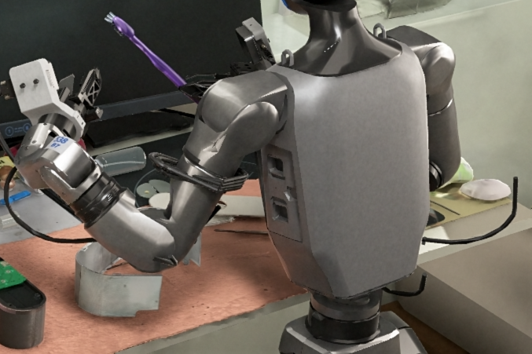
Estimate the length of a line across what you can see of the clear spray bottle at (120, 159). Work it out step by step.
Real size: about 3.3 cm
Opposite edges: (118, 150), (124, 173)
Apparent size = sqrt((124 - 118)^2 + (173 - 150)^2) = 24 px
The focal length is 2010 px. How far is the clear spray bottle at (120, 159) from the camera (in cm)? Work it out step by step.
Depth = focal length * real size / apparent size = 2010 * 3.3 / 24 = 276.4 cm
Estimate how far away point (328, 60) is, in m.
2.360
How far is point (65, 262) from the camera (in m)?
2.614
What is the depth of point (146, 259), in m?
2.356
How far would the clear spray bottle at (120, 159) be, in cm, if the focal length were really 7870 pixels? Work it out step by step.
Depth = focal length * real size / apparent size = 7870 * 3.3 / 24 = 1082.1 cm
